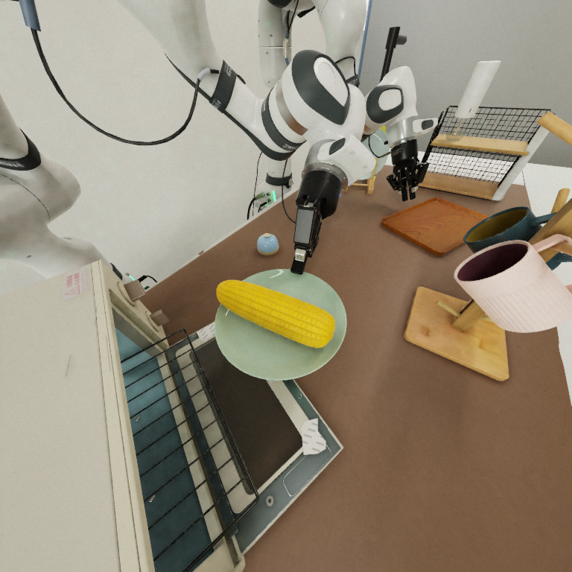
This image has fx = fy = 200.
I need the actual distance from the wooden mug tree at pixel x=454, y=331 to the white cylinder at pixel x=480, y=85, not the on-screen one. Answer in inches. Reply in plain English. Answer: approx 32.1 inches
For this photo, is the white cylinder at pixel x=480, y=85 or the yellow corn at pixel x=288, y=313 closer to the camera? Reply in plain English. Answer: The yellow corn is closest.
Is the two-tier storage rack at pixel x=480, y=144 more distant from the camera than 50 inches? Answer yes or no. Answer: No.
How far is the brown wooden tray at pixel x=441, y=230 located from the two-tier storage rack at pixel x=480, y=144, in inches? Reply in plain English. Answer: About 15.4 inches.
Find the distance between the wooden mug tree at pixel x=454, y=331 and the camera. Answer in inches. Reply in plain English. Answer: 15.6 inches from the camera.
whats closer to the camera the white rack side covering at pixel x=505, y=185 or the pink mug at pixel x=495, y=281
Reply in plain English. Answer: The closer one is the pink mug.
Find the distance between the brown wooden tray at pixel x=441, y=230 and the camera. Answer in inches. Reply in plain English. Answer: 25.2 inches.
